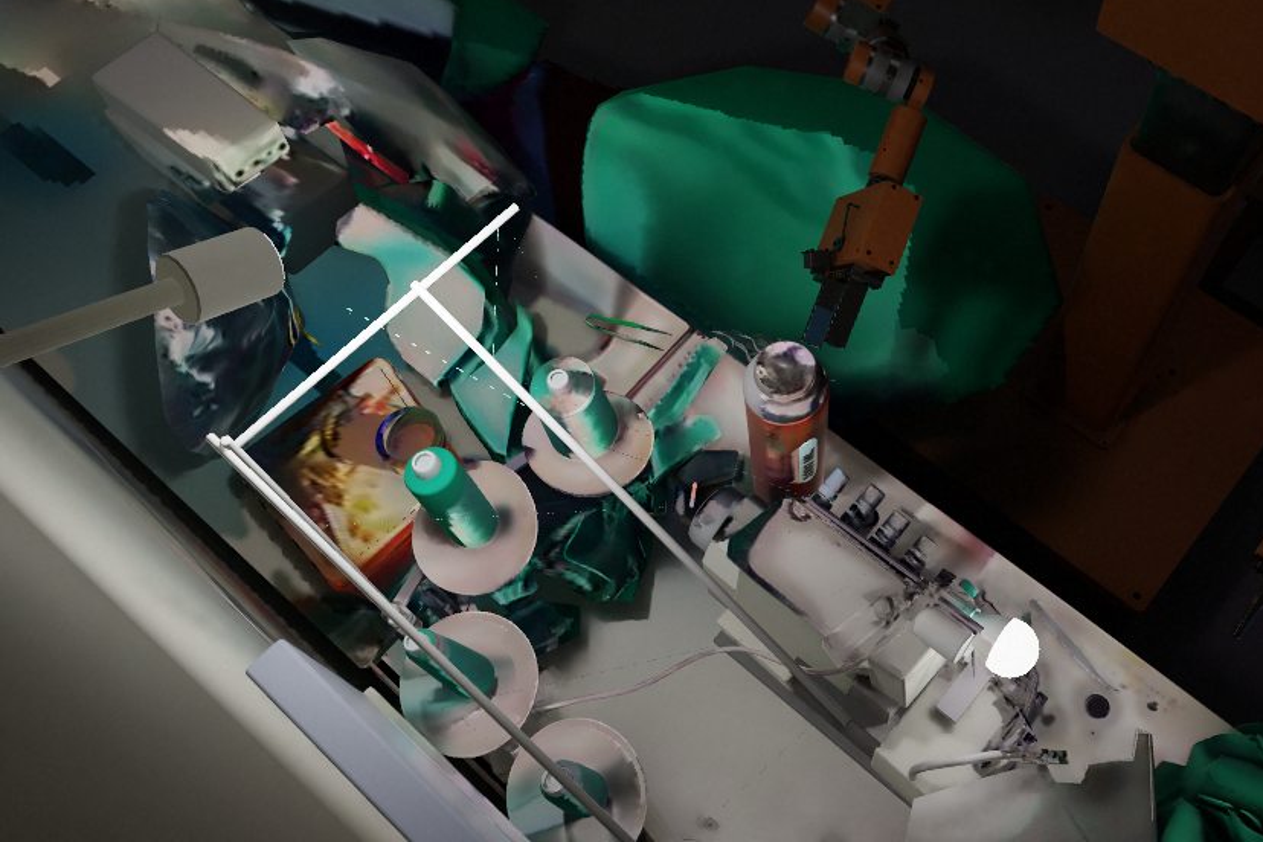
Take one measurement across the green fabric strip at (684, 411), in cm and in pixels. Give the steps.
Physical size ≈ 8.7 cm
Opposite edges: (663, 395), (718, 437)
Size in the image = √((718 - 663)² + (437 - 395)²) = 69 px
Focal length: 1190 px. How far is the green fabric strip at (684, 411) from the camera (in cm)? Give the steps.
Distance = focal length · physical size / size in the image = 1190 · 8.7 / 69 = 150.0 cm
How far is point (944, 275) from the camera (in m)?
1.704
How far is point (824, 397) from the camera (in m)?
1.170
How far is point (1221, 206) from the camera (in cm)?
139.2
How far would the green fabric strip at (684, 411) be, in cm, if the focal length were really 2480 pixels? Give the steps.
Distance = focal length · physical size / size in the image = 2480 · 8.7 / 69 = 312.7 cm
